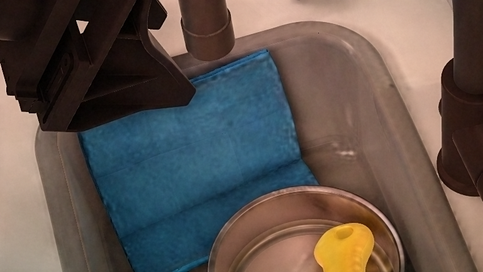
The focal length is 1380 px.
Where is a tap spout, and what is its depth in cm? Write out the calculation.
Position in the image: (208, 44)
Edges: (183, 32), (232, 24)
Apparent span = √((232 - 183)² + (32 - 24)²) = 50 px
True span ≈ 2.3 cm
Depth = focal length · true span / apparent span = 1380 · 2.3 / 50 = 63.5 cm
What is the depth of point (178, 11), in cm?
75.5
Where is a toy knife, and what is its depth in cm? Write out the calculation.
Position in the image: (349, 243)
Edges: (315, 247), (373, 247)
Apparent span = 373 - 315 = 58 px
True span ≈ 3.0 cm
Depth = focal length · true span / apparent span = 1380 · 3.0 / 58 = 71.4 cm
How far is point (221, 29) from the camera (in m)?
0.619
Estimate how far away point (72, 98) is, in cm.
62.6
